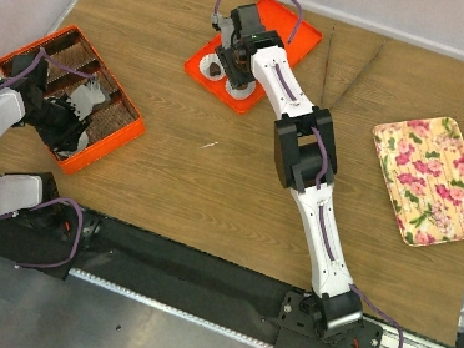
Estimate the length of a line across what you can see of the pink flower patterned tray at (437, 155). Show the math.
Physical span ~ 29.8 cm
Edges: (416, 119), (451, 241)
Span in pixels = sqrt((451 - 416)**2 + (241 - 119)**2) = 127 px
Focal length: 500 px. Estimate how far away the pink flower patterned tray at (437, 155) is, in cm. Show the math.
Depth = focal length * physical span / span in pixels = 500 * 29.8 / 127 = 117.3 cm
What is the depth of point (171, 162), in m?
1.117
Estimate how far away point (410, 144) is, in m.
1.177
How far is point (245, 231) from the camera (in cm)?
105.8
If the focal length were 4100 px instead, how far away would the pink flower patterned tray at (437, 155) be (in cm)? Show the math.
Depth = focal length * physical span / span in pixels = 4100 * 29.8 / 127 = 962.0 cm
